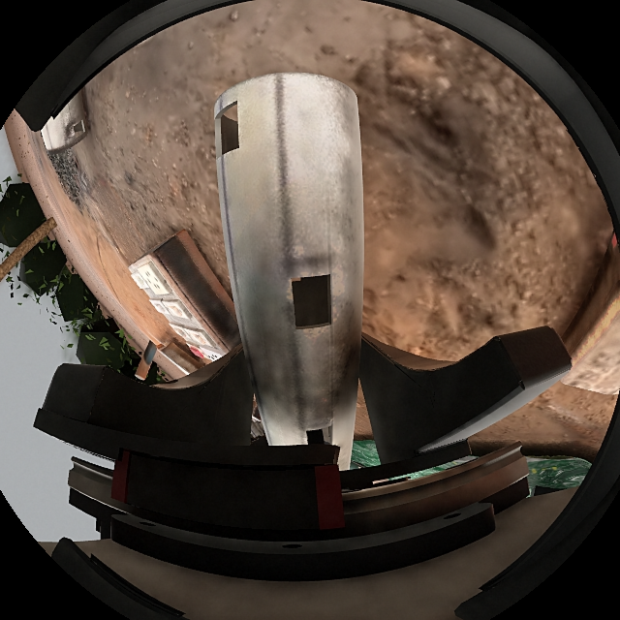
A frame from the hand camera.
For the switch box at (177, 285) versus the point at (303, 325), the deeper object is the switch box at (177, 285).
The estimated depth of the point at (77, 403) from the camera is 2.7 cm.
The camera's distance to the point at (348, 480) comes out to 6.0 cm.
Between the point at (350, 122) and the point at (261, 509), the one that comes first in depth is the point at (261, 509).
